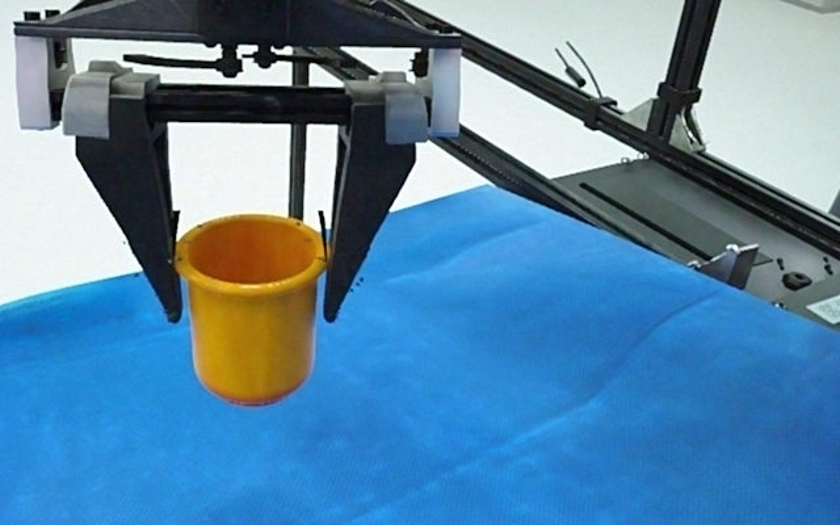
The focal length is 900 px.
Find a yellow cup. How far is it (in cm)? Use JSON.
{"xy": [239, 255], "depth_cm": 37.5}
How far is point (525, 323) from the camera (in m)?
0.510
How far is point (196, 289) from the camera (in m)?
0.335
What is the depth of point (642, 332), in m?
0.481
